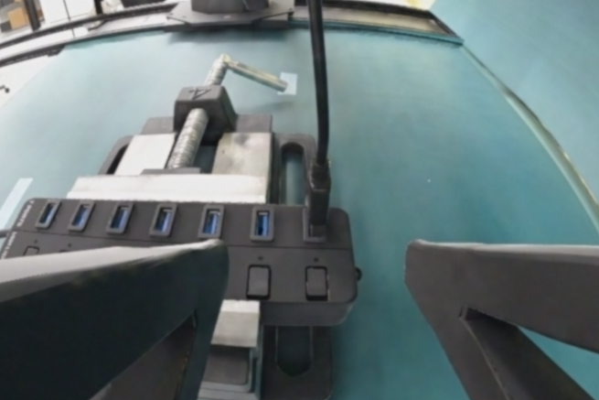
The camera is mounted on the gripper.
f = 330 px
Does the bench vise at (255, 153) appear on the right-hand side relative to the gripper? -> No
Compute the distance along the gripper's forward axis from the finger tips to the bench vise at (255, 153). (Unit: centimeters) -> 14.0cm
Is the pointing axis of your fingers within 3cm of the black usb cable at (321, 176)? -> Yes
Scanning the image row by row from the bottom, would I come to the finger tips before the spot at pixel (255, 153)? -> Yes
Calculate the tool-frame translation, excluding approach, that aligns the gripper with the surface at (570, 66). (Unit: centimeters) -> 31.4cm to the right / 11.1cm up
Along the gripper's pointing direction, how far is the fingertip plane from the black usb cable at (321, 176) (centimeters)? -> 4.3cm
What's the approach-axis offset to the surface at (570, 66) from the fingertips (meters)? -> 0.213m
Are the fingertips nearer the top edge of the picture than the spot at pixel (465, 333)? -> Yes
